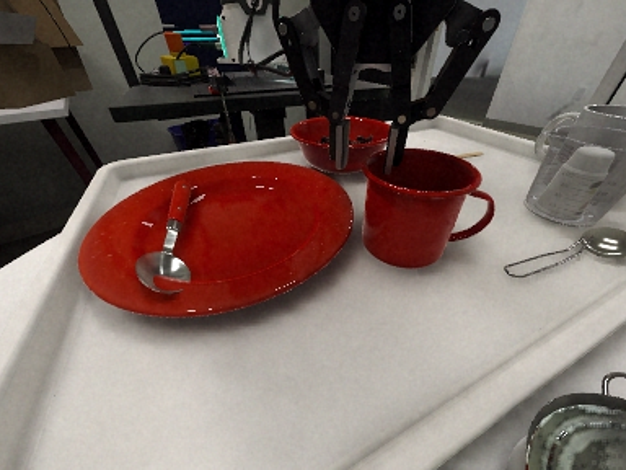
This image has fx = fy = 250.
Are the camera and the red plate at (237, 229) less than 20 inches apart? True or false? true
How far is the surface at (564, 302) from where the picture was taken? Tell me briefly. Around 7.2 inches.
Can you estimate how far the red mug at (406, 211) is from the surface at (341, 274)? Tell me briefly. Best guess: 3.0 inches.
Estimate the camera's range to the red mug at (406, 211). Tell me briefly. About 7.1 inches from the camera.
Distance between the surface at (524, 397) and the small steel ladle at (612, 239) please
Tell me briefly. Roughly 9.0 inches in a straight line.
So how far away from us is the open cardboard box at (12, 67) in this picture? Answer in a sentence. The camera is 32.9 inches from the open cardboard box at (12, 67).
